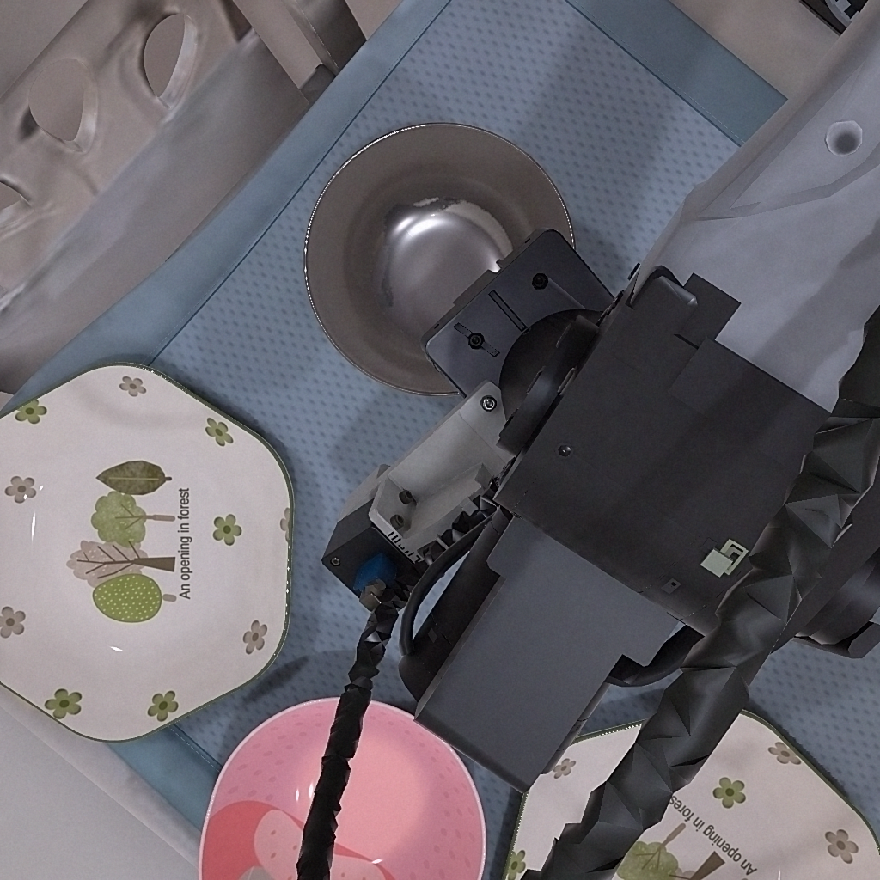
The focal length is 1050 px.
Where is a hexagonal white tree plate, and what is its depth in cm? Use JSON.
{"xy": [149, 543], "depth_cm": 57.3}
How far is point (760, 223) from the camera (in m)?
0.184
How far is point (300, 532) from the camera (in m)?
0.573
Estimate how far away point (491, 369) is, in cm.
37.9
